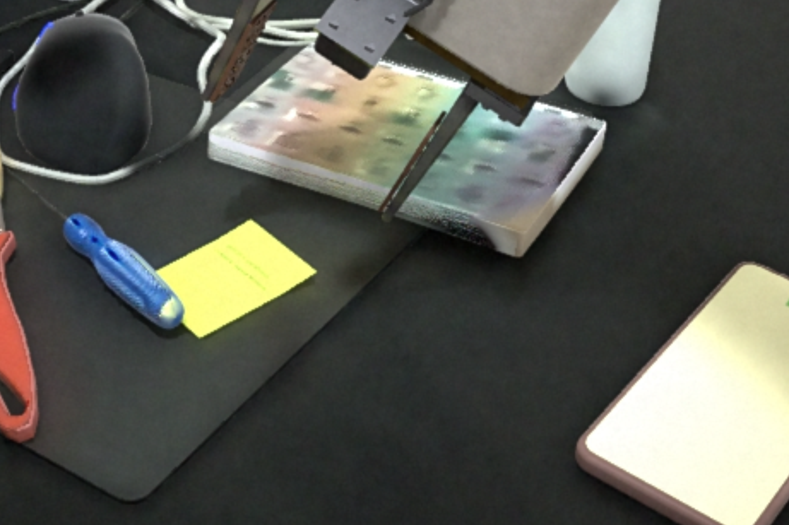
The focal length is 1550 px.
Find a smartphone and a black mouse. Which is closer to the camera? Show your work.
Smartphone: pixel (690, 447), depth ≈ 61.7 cm
Black mouse: pixel (59, 118), depth ≈ 76.3 cm
Comparison: 61.7 < 76.3
Closer to the camera: smartphone
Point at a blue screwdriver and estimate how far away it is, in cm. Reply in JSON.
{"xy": [156, 305], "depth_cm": 66.3}
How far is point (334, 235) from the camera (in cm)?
73.5
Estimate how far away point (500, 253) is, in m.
0.732
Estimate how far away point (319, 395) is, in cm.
64.9
